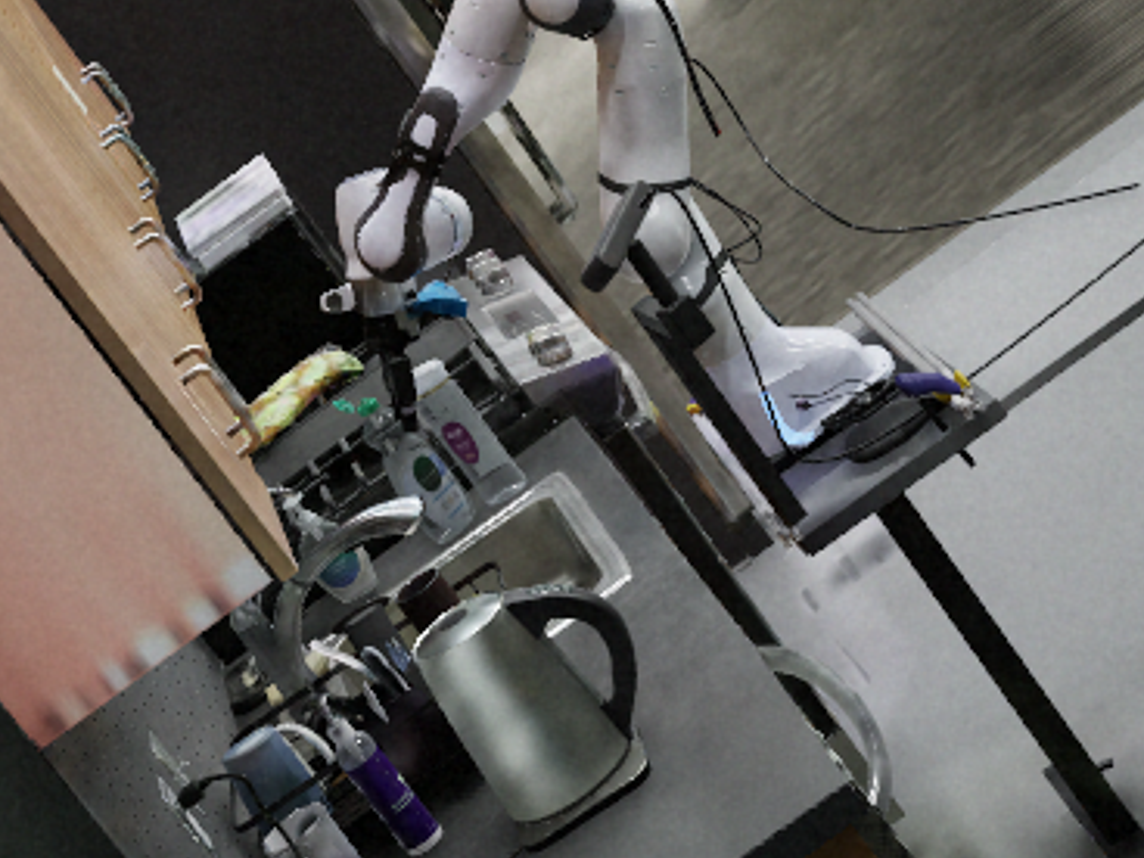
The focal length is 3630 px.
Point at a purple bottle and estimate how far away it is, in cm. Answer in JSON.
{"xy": [362, 766], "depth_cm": 405.2}
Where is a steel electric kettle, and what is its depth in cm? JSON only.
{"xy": [508, 666], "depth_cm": 384.1}
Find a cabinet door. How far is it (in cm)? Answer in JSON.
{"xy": [225, 458], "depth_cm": 353.3}
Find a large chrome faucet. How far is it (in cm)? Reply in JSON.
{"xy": [281, 654], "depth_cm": 465.2}
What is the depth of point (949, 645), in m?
5.88
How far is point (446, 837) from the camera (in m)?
4.08
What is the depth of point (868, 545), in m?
6.45
